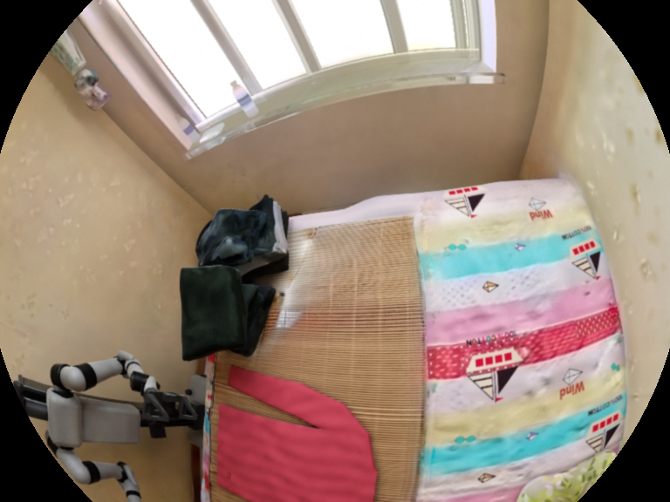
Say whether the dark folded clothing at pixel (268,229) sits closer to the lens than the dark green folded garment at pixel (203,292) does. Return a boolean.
False
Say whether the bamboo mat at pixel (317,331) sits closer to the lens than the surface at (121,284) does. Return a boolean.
True
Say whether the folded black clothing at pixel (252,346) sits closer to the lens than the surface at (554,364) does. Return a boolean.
False
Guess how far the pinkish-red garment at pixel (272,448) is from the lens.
Approximately 56.9 cm.
